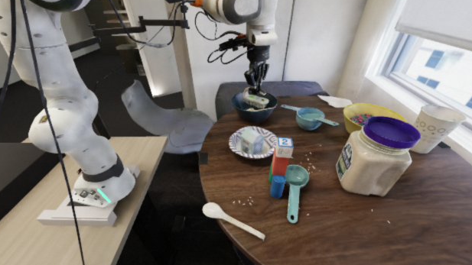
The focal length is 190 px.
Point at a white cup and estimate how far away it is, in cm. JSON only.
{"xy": [439, 117], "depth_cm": 54.7}
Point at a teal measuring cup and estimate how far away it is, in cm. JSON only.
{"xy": [293, 179], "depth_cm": 49.7}
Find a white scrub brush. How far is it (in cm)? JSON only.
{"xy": [260, 100], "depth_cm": 71.0}
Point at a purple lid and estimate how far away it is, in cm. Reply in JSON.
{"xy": [398, 136], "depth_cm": 39.2}
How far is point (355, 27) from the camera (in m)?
1.657
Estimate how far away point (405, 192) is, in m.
0.460
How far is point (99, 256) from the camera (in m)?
0.602
